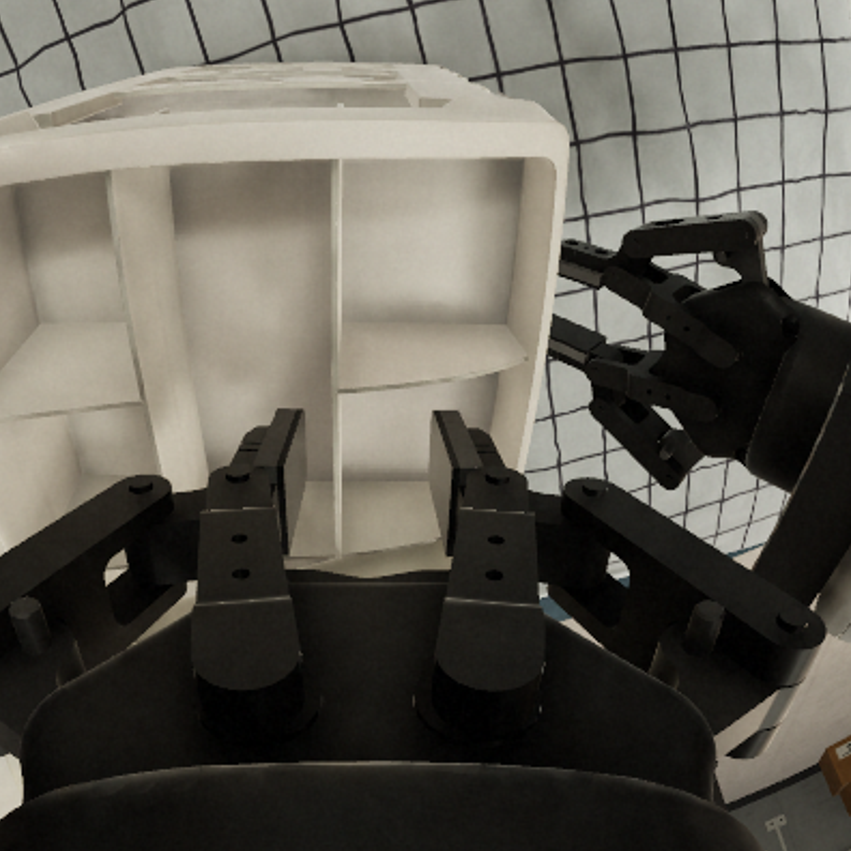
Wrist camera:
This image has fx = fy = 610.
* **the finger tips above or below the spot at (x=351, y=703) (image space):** Above.
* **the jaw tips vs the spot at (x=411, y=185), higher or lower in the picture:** Lower.
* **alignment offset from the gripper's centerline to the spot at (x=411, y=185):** Right 1.2 centimetres, up 6.7 centimetres.
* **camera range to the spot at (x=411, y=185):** 15.5 centimetres.
